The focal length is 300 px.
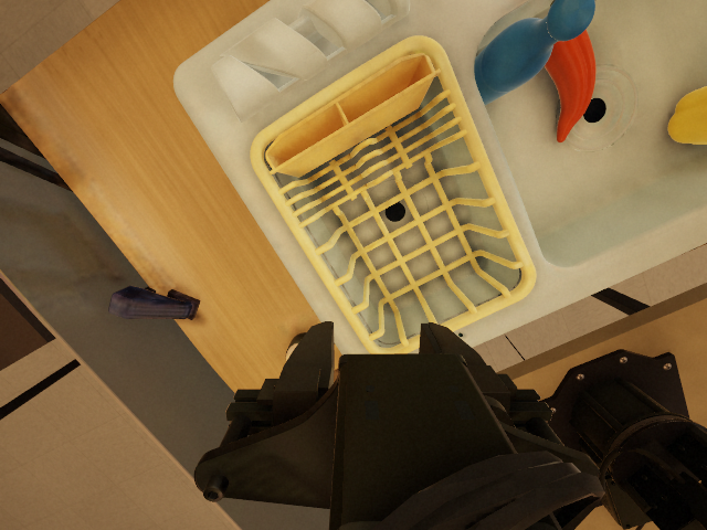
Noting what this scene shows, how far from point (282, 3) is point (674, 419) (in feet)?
1.557

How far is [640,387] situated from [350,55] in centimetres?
46.9

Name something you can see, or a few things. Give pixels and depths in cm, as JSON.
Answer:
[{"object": "yellow dish rack", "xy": [339, 126], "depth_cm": 21.2}]

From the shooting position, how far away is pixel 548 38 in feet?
0.453

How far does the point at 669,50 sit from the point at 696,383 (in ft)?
1.232

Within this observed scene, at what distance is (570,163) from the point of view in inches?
9.67

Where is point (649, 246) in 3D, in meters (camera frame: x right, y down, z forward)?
(0.204, -0.013, 0.205)

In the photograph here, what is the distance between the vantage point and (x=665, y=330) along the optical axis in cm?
33.7

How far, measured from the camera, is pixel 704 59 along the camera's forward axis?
0.731ft

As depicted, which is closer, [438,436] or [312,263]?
[438,436]

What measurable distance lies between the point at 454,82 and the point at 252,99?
0.117 metres

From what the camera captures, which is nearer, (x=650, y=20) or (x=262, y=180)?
(x=262, y=180)

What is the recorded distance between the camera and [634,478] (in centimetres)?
29.6

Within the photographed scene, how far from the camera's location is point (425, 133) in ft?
0.771

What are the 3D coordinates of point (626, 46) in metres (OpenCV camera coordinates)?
(0.204, -0.162, 0.221)

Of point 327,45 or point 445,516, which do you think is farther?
point 327,45

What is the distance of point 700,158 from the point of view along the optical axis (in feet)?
0.784

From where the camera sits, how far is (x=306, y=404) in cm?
8.5
